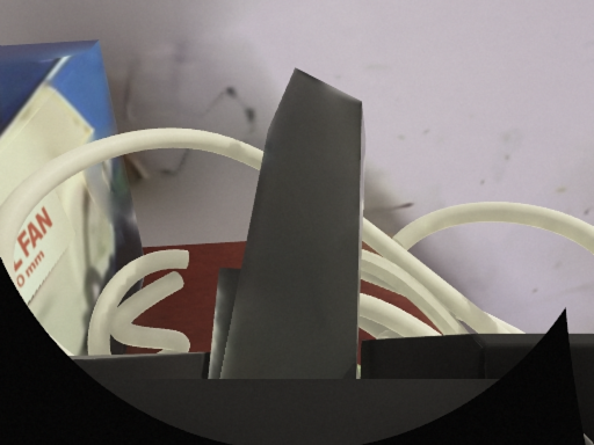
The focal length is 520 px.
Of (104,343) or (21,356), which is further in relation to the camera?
(104,343)

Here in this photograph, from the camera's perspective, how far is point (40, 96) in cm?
25.6

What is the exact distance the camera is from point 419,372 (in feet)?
0.253

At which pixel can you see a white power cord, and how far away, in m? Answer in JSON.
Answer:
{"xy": [427, 299], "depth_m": 0.173}

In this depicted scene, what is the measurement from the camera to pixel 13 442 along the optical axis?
0.016 metres

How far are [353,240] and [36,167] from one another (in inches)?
6.79

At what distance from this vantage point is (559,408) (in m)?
0.016

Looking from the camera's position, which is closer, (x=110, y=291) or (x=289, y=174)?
(x=289, y=174)

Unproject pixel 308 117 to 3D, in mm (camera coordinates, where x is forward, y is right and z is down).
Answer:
(156, 3, -32)

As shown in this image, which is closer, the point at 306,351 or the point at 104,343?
the point at 306,351

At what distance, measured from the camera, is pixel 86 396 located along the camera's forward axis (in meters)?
0.016

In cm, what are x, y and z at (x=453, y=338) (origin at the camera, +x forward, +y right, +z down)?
(6.3, 1.9, 1.4)

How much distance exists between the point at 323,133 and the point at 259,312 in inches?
2.38

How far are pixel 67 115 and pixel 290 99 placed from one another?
168 mm

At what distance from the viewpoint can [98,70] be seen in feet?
1.106

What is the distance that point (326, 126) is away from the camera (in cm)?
15.4

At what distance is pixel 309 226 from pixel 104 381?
3.26 inches

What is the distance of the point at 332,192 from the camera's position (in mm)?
139
